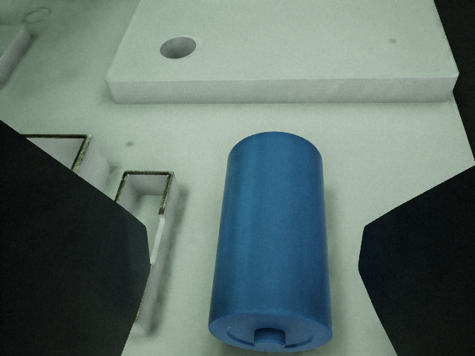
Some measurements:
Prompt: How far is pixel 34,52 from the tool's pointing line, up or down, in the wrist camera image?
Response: up: 1.8 centimetres

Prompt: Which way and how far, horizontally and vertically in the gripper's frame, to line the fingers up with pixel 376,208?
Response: right: 4.5 centimetres, down: 1.9 centimetres

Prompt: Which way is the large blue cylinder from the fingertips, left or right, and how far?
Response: right: 0.5 centimetres

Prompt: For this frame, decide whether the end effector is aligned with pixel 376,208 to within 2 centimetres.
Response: nope

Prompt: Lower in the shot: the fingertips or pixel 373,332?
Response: pixel 373,332

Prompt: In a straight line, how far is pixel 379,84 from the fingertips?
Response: 11.0 centimetres

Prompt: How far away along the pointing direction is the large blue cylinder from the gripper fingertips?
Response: 2.0 centimetres

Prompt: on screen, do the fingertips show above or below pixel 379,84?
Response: below

